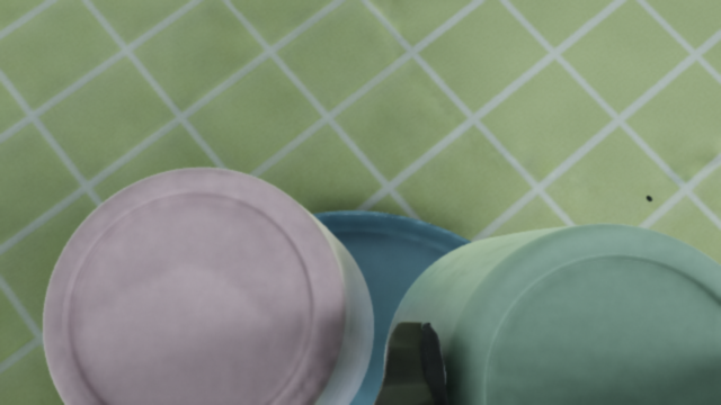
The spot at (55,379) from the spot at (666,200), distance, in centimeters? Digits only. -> 24
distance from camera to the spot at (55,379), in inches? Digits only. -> 5
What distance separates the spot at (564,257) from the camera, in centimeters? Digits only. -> 11
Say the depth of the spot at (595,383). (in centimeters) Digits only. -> 11
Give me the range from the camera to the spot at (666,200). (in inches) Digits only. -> 11
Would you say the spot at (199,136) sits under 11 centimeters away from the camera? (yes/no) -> No.
